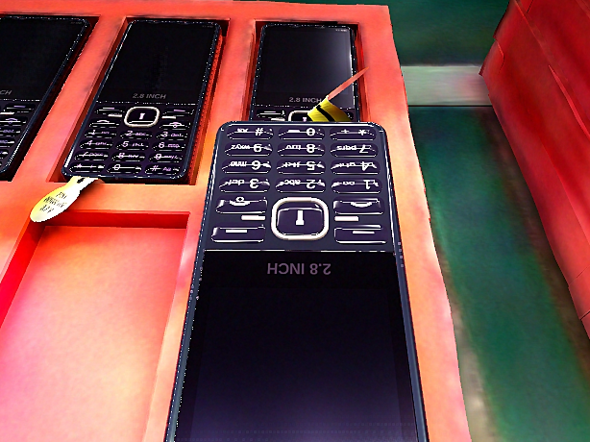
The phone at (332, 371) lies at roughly 3.8 inches from the camera.
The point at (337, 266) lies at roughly 4.4 inches from the camera.
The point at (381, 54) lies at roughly 9.8 inches from the camera.
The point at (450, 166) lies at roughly 9.2 inches from the camera.
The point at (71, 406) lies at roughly 5.6 inches from the camera.
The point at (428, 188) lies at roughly 8.8 inches from the camera.
